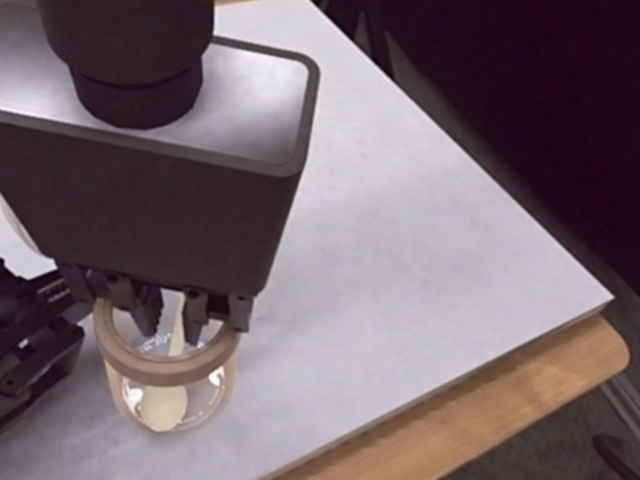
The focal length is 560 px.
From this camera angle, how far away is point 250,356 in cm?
39.3

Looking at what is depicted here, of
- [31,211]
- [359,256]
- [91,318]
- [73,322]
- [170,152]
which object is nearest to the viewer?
[170,152]

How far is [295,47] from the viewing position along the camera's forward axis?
64.4 centimetres

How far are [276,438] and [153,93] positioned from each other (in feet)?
0.92

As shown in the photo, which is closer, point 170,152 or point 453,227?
point 170,152

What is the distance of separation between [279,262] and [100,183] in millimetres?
293

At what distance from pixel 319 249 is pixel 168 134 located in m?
0.32

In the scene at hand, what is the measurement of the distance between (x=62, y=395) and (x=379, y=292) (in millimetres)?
239

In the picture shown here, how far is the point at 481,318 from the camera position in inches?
17.74

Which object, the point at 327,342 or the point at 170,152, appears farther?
the point at 327,342

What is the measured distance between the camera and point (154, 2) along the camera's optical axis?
107 millimetres

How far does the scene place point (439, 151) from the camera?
1.876 feet

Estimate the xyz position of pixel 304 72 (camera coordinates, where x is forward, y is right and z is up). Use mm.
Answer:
(163, -5, 48)

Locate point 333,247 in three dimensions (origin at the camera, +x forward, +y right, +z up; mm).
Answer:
(469, 11, -6)

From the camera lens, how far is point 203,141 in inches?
5.74

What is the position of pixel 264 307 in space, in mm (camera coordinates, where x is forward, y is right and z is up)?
(420, -42, -50)

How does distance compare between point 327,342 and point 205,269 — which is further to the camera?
point 327,342

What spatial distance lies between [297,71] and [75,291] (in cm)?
16.4

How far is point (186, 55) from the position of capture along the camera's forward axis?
0.412 ft

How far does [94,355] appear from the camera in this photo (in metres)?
0.37

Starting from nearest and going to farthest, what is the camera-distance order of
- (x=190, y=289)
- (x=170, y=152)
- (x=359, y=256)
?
(x=170, y=152)
(x=190, y=289)
(x=359, y=256)

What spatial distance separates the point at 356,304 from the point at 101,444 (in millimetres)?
204

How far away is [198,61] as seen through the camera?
0.460 feet
